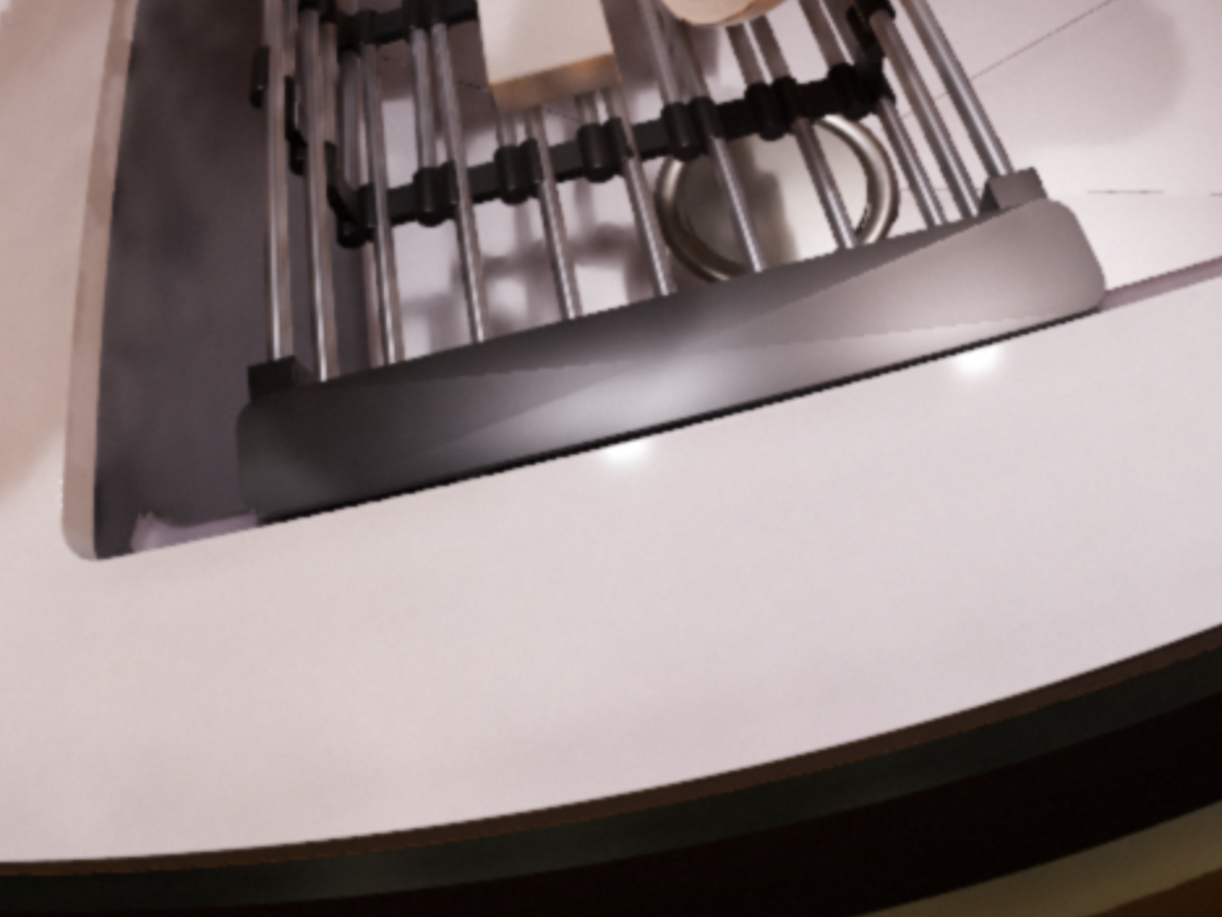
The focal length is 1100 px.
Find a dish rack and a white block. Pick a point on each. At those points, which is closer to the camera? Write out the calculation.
Dish rack: pixel (1045, 254), depth ~ 24.8 cm
White block: pixel (557, 58), depth ~ 38.3 cm
Depths: 24.8 < 38.3
Answer: dish rack
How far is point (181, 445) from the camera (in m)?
0.313
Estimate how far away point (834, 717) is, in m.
0.181
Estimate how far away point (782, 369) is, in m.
0.249
